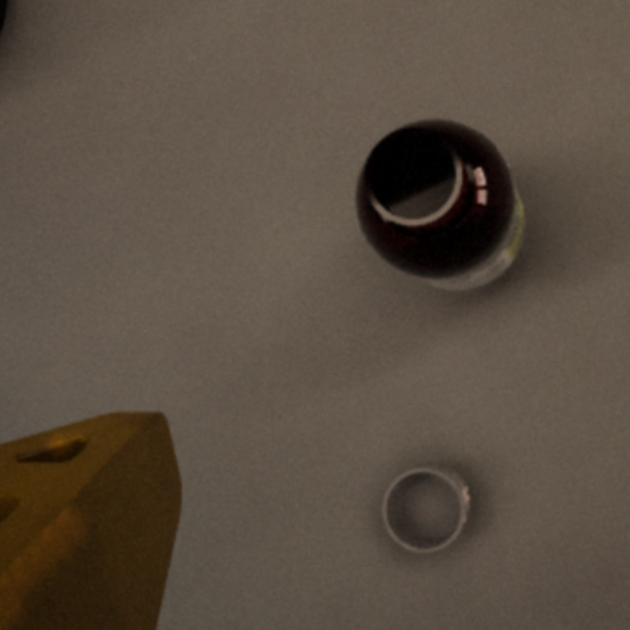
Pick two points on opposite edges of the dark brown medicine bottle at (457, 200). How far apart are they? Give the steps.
Physical span ≈ 4.7 cm
Endpoints: (361, 232), (515, 181)
Span in the image = √((515 − 361)² + (232 − 181)²) = 162 px
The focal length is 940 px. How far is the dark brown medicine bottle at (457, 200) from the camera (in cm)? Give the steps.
Depth = focal length × physical span ÷ span in the image = 940 × 4.7 ÷ 162 = 27.3 cm
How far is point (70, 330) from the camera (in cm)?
37.5
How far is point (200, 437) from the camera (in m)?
0.366
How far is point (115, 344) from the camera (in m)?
0.372
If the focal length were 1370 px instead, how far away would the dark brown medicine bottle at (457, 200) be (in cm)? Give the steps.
Depth = focal length × physical span ÷ span in the image = 1370 × 4.7 ÷ 162 = 39.7 cm
